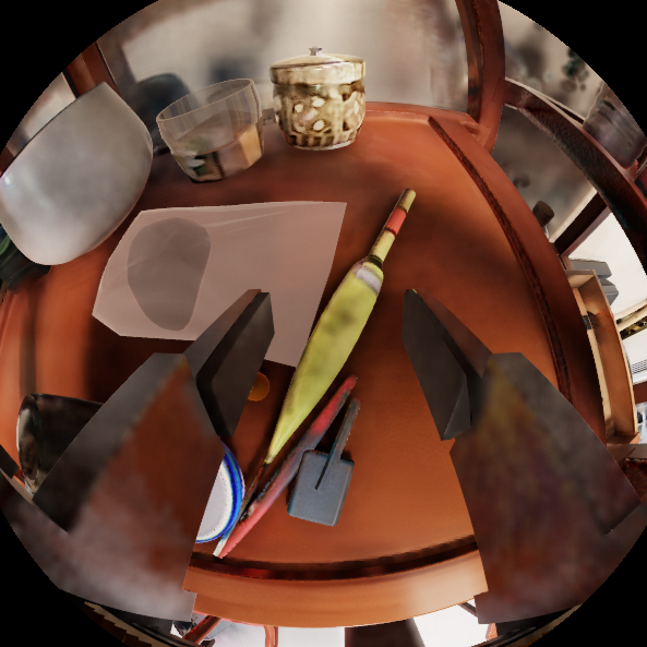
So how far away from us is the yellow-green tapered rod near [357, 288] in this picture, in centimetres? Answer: about 9.5 centimetres
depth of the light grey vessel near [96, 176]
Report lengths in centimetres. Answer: about 8.8 centimetres
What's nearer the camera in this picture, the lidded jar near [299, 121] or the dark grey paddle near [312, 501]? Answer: the dark grey paddle
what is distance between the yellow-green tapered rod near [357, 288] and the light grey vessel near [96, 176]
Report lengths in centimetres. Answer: about 15.9 centimetres
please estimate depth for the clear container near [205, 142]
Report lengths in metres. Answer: about 0.109 metres
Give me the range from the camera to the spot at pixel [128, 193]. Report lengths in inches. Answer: about 4.7 inches
